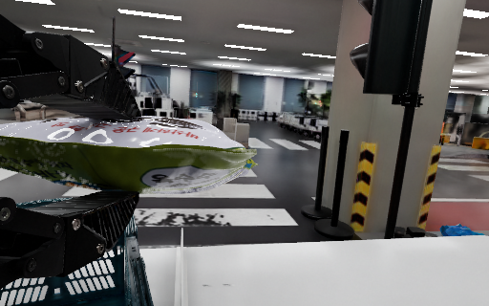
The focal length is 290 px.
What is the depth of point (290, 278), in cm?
54.7
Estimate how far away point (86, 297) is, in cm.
44.2
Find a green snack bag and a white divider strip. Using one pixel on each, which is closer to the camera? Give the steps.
Green snack bag: at (128, 166), depth ≈ 14.6 cm
White divider strip: at (181, 275), depth ≈ 45.5 cm
Comparison: 14.6 < 45.5
Closer: green snack bag
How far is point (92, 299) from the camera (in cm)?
44.6
